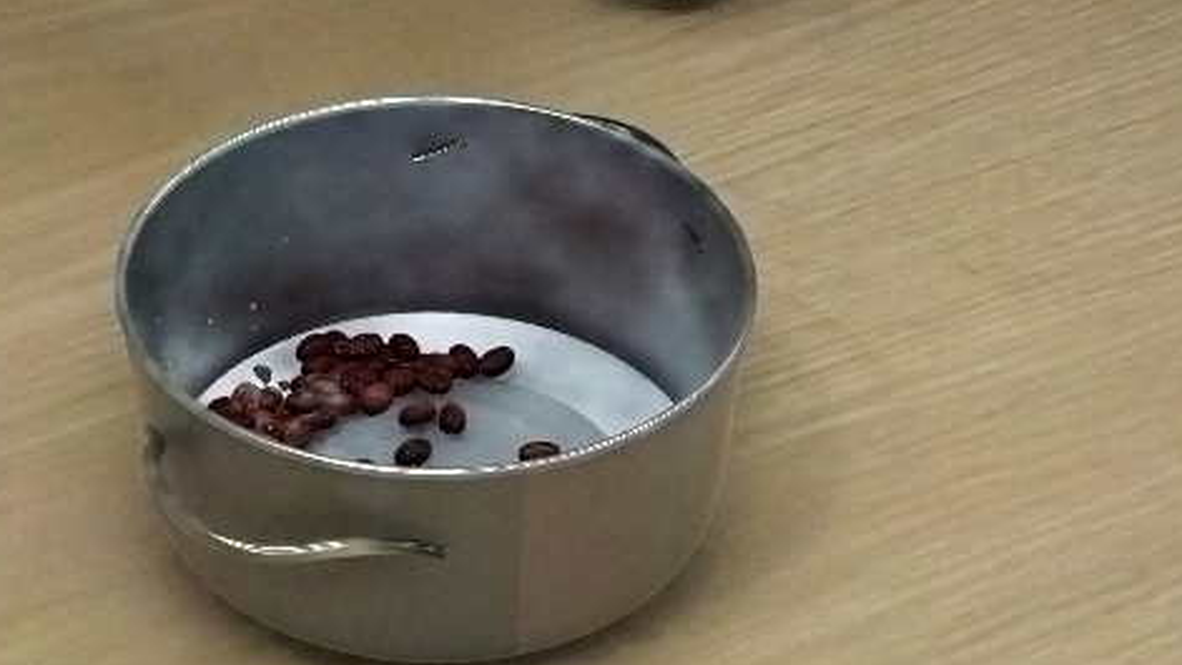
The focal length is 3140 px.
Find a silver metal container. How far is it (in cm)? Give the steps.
Pixel: (598, 530)
Edges: (133, 378), (739, 378)
Size in the image = 739 - 133 = 606 px
Real size: about 11.0 cm
Distance from the camera = focal length * real size / size in the image = 3140 * 11.0 / 606 = 57.0 cm
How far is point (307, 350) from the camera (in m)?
0.646
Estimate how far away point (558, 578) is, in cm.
57.1
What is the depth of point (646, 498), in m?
0.570
